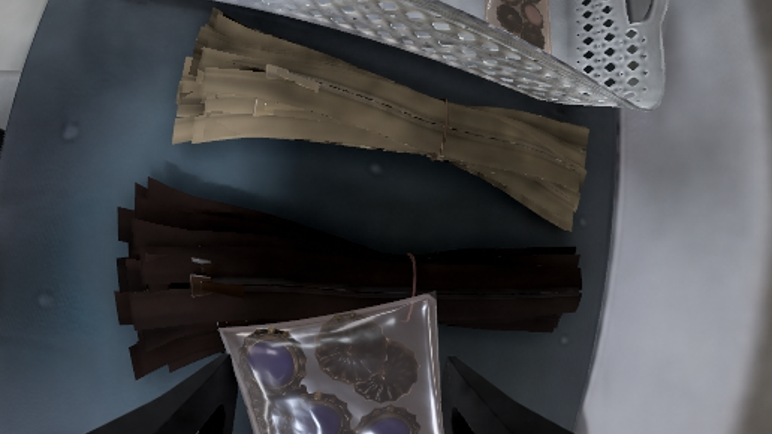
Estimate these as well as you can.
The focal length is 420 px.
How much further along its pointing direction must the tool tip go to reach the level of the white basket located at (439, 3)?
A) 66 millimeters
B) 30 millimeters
A
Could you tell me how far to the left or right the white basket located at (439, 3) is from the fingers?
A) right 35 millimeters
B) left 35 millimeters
A
